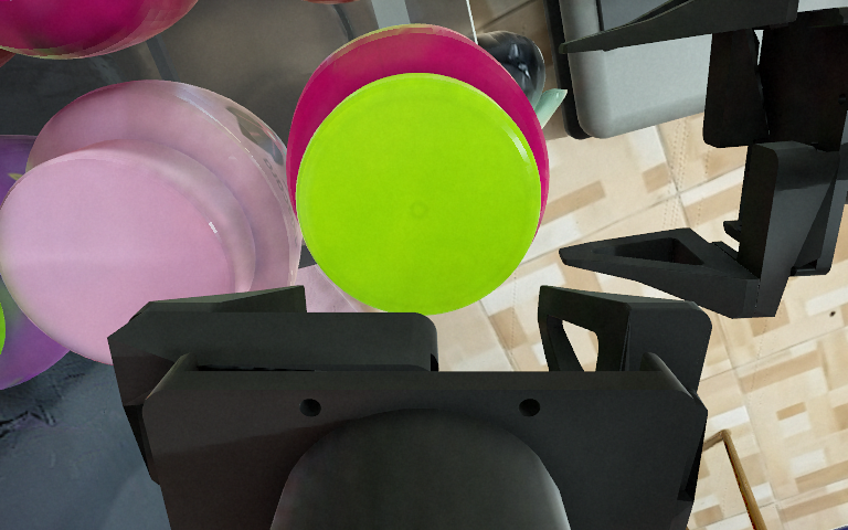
Input: Which side would I find pixel (831, 202) on relative to my fingers, left or right?
Output: Right.
Input: Measure the gap from the fingertips to pixel (394, 36). Report lengths in meters. Round it.
Output: 0.10 m.
Input: Give me the side offset to pixel (141, 150), measured from the fingertips. Report lengths in meters. Round it.
Output: Left: 0.10 m.
